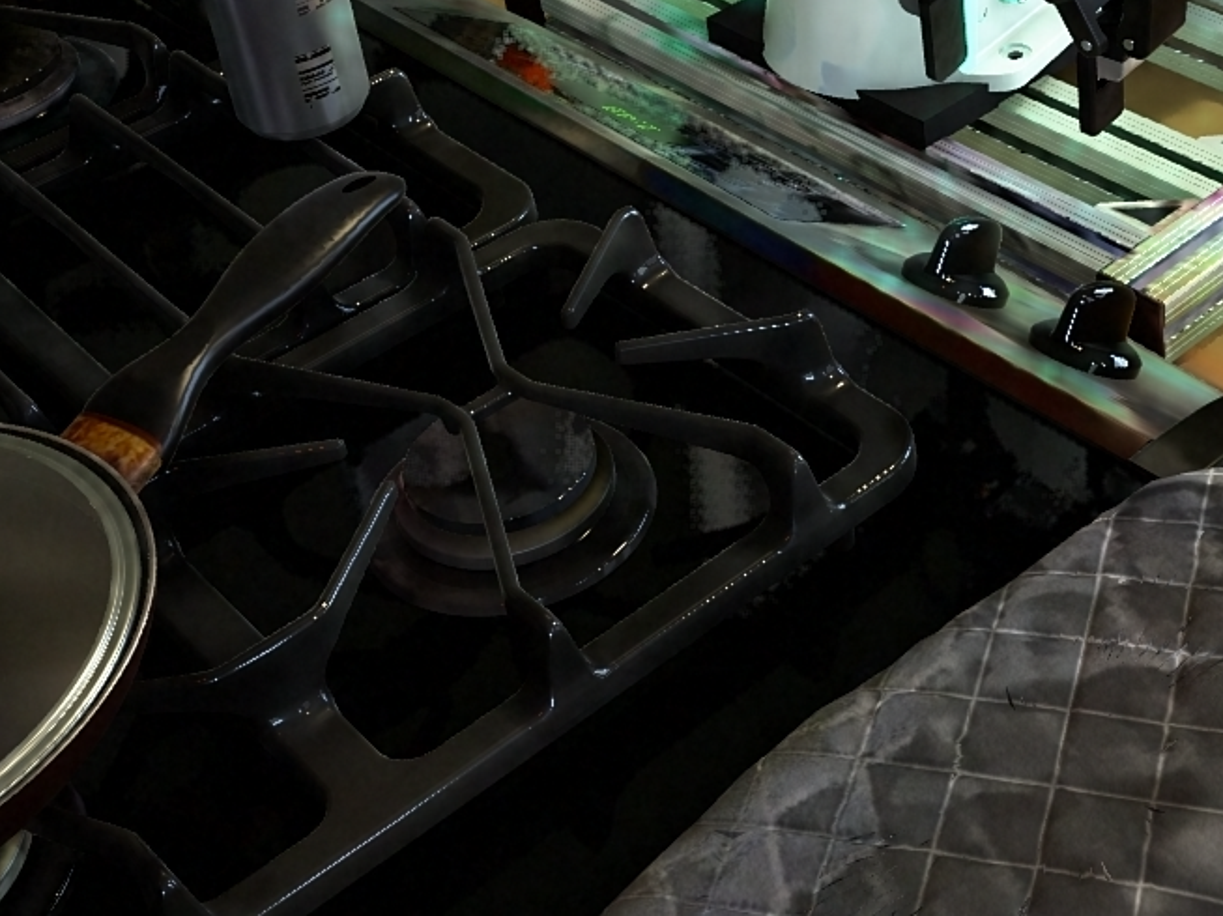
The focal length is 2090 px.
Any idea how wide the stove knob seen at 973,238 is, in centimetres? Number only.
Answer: 4.1
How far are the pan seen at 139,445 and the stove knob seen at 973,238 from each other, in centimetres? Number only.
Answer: 35.3
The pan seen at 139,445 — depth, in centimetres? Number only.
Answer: 66.1
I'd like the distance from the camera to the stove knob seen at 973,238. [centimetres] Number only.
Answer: 86.6
